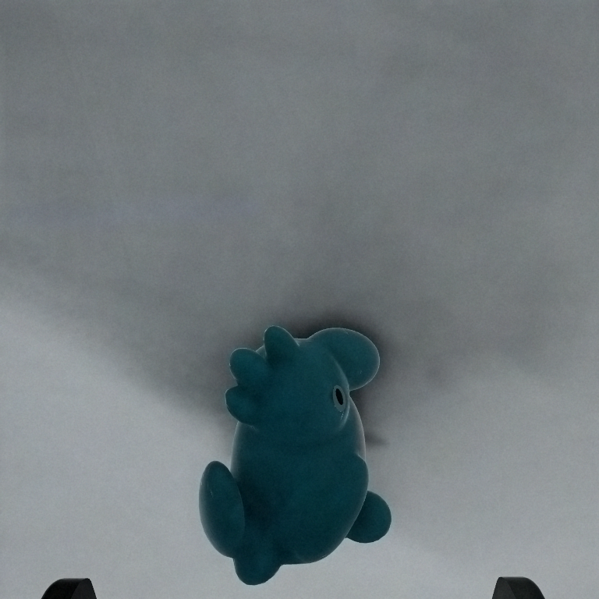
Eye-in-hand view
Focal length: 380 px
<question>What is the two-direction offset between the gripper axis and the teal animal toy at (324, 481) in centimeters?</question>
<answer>0.9 cm right, 0.1 cm up</answer>
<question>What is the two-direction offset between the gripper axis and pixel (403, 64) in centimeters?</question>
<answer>3.1 cm right, 11.4 cm up</answer>
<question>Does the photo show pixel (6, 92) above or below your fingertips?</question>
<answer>above</answer>
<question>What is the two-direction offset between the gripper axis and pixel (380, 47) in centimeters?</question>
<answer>2.4 cm right, 11.8 cm up</answer>
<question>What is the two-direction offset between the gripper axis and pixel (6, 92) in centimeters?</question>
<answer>8.2 cm left, 10.7 cm up</answer>
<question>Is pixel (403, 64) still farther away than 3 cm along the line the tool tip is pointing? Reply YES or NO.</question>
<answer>YES</answer>
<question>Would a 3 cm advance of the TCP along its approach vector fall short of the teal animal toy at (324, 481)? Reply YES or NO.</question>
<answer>NO</answer>
